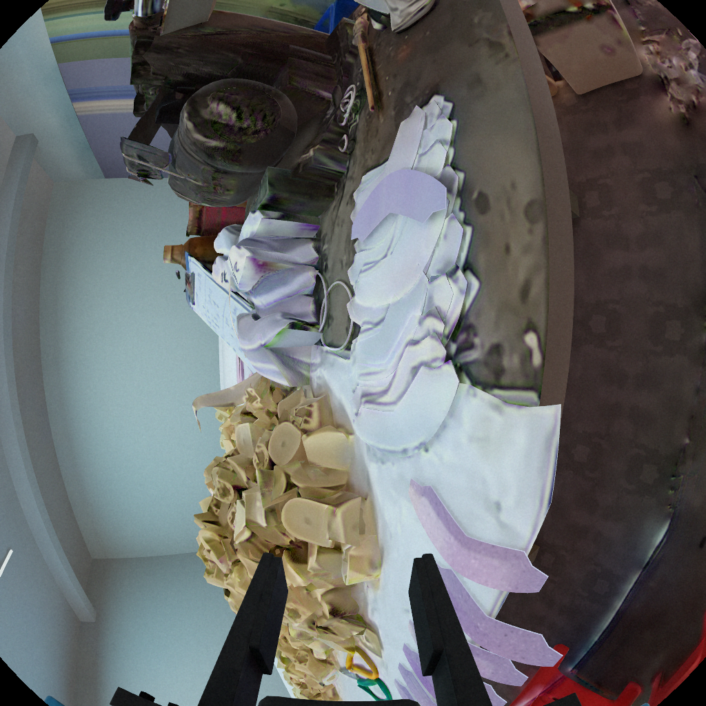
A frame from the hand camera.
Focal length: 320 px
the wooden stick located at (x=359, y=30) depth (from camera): 217mm
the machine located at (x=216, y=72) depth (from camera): 235mm
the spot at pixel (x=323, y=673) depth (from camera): 344mm
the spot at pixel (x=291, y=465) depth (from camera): 296mm
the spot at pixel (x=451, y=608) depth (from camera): 73mm
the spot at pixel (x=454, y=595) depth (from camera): 163mm
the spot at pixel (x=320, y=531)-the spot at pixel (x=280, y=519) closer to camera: The spot at pixel (x=320, y=531)
